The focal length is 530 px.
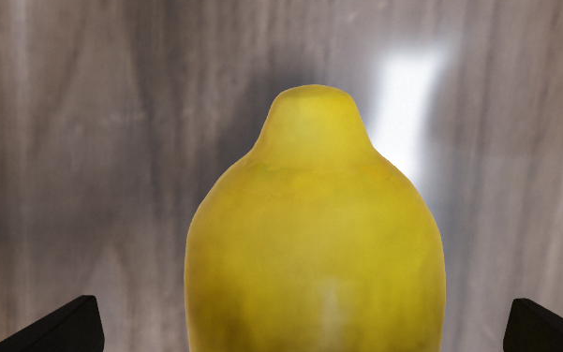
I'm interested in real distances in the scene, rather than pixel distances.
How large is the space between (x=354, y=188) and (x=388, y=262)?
14 mm

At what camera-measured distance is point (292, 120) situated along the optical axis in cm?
9.9

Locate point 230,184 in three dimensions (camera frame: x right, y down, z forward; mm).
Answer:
(-10, 2, 102)

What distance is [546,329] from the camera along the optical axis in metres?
0.096

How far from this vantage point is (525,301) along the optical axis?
0.107 m

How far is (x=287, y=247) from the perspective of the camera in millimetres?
89

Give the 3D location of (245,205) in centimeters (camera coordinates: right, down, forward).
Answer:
(-0.6, 0.5, 9.5)

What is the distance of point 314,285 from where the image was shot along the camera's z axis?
0.087 metres

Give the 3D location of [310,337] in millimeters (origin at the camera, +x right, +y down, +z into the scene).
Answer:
(5, 27, 88)

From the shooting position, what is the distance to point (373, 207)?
0.306 ft

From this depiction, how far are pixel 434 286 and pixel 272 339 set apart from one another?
0.106 ft

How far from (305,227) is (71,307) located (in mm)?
51

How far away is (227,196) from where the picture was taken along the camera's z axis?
10.0cm

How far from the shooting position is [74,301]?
107 millimetres

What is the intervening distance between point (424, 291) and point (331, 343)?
0.021m

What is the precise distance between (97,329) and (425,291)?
7.0cm

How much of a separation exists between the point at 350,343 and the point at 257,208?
0.092ft

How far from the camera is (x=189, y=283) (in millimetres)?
104
